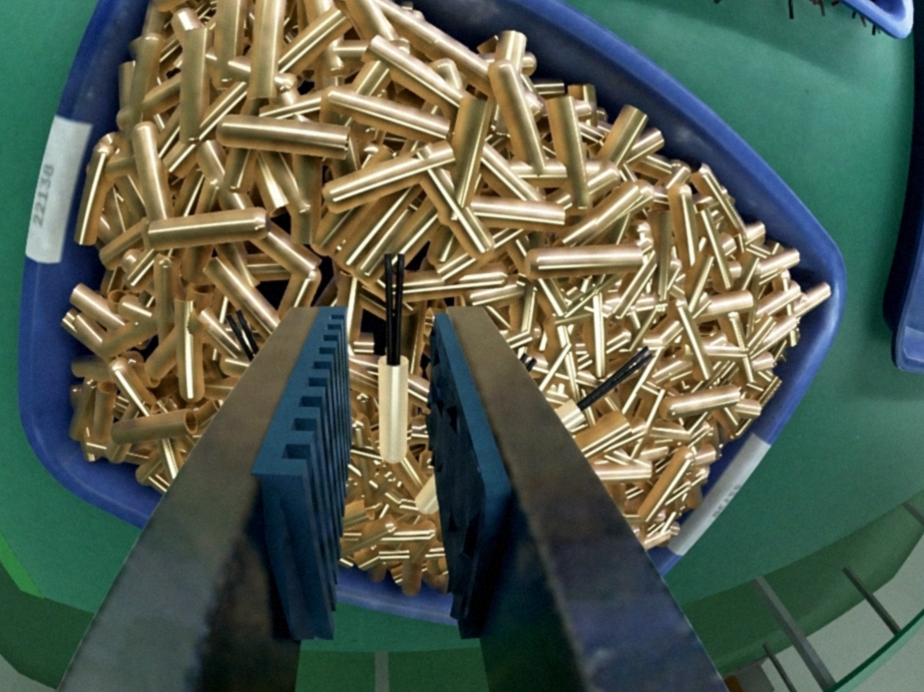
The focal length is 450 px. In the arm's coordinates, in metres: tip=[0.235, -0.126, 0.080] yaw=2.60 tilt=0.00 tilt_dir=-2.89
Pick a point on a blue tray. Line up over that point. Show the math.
Blue tray: pixel (920, 316)
Going straight down, the gripper lands at: (386, 346)
Gap right in the image: about 0.268 m
Gap up in the image: about -0.002 m
Image right, in the arm's axes = (cos(yaw), sin(yaw)) = (cos(2.60), sin(2.60)) = (-0.857, 0.516)
Image up, in the arm's axes = (-sin(yaw), cos(yaw)) = (-0.516, -0.857)
Move = gap right * image right + gap up * image up = 0.268 * (-0.857, 0.516) + (-0.002) * (-0.516, -0.857) = (-0.229, 0.140) m
Goal = tip + move = (0.235, -0.126) + (-0.229, 0.140) = (0.006, 0.014) m
Length of the move = sqrt((-0.229)^2 + 0.140^2) = 0.268 m
Lined up before moving (within 0.02 m)? 0.268 >= 0.02, so no
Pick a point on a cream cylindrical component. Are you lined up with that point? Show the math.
Cream cylindrical component: pixel (391, 429)
Going straight down, the gripper lands at: (386, 346)
Gap right in the image: about 0.000 m
Gap up in the image: about -0.016 m
Image right, in the arm's axes = (cos(yaw), sin(yaw)) = (cos(2.60), sin(2.60)) = (-0.857, 0.516)
Image up, in the arm's axes = (-sin(yaw), cos(yaw)) = (-0.516, -0.857)
Move = gap right * image right + gap up * image up = 0.000 * (-0.857, 0.516) + (-0.016) * (-0.516, -0.857) = (0.008, 0.014) m
Goal = tip + move = (0.235, -0.126) + (0.008, 0.014) = (0.243, -0.112) m
Length of the move = sqrt(0.008^2 + 0.014^2) = 0.016 m
Lined up (within 0.02 m)? 0.016 < 0.02, so yes
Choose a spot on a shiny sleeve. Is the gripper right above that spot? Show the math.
Shiny sleeve: pixel (669, 408)
Going straight down, the gripper lands at: (386, 346)
Gap right in the image: about 0.065 m
Gap up in the image: about -0.016 m
Image right, in the arm's axes = (cos(yaw), sin(yaw)) = (cos(2.60), sin(2.60)) = (-0.857, 0.516)
Image up, in the arm's axes = (-sin(yaw), cos(yaw)) = (-0.516, -0.857)
Move = gap right * image right + gap up * image up = 0.065 * (-0.857, 0.516) + (-0.016) * (-0.516, -0.857) = (-0.047, 0.047) m
Goal = tip + move = (0.235, -0.126) + (-0.047, 0.047) = (0.188, -0.079) m
Length of the move = sqrt((-0.047)^2 + 0.047^2) = 0.066 m
Lined up (within 0.02 m)? 0.066 >= 0.02, so no
